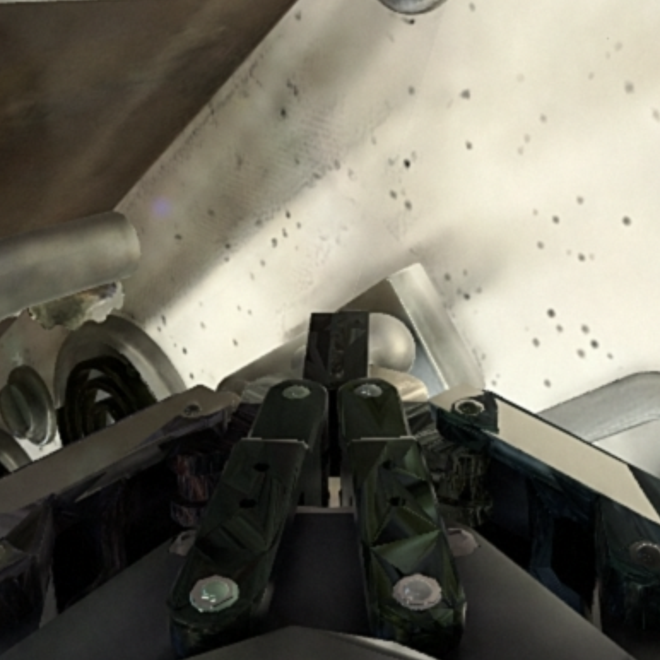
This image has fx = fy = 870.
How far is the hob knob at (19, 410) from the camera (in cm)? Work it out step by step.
Physical size ≈ 3.6 cm
Opposite edges: (7, 385), (32, 435)
Apparent size = sqrt((32 - 7)^2 + (435 - 385)^2) = 56 px
Depth = focal length * physical size / apparent size = 870 * 3.6 / 56 = 55.9 cm
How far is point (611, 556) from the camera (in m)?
0.119
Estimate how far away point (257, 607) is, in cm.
10.6
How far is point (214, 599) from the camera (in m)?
0.106
